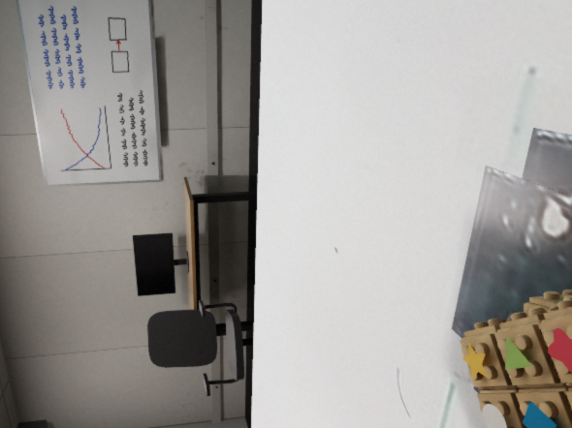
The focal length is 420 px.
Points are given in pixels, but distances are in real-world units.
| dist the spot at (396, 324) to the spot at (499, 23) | 216 millimeters. |
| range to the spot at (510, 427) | 155 millimeters. |
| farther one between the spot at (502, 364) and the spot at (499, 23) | The spot at (499, 23). |
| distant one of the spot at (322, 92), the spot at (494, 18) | The spot at (322, 92). |
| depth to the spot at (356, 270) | 411 millimeters. |
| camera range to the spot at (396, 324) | 349 millimeters. |
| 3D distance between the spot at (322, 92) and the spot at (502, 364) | 357 millimeters. |
